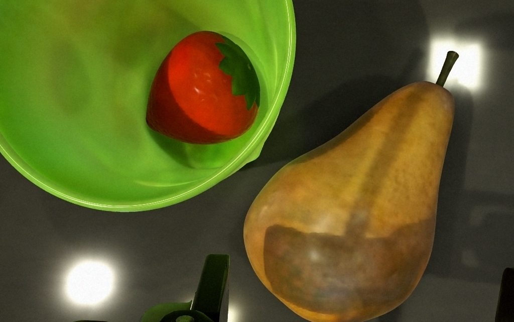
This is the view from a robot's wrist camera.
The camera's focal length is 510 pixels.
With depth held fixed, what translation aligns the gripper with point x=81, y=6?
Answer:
left 3.6in, then up 3.3in
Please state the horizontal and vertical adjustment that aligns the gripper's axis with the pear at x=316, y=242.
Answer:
left 0.5in, then up 0.3in
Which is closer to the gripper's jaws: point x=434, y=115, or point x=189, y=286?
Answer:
point x=434, y=115
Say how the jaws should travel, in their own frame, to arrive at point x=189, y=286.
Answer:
left 2.5in, then down 1.4in, then forward 2.5in
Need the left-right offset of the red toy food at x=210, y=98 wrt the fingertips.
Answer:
left 2.0in
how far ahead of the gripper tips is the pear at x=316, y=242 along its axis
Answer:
0.2in
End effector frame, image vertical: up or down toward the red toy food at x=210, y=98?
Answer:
up
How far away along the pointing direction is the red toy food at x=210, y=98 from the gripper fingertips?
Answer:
1.5in
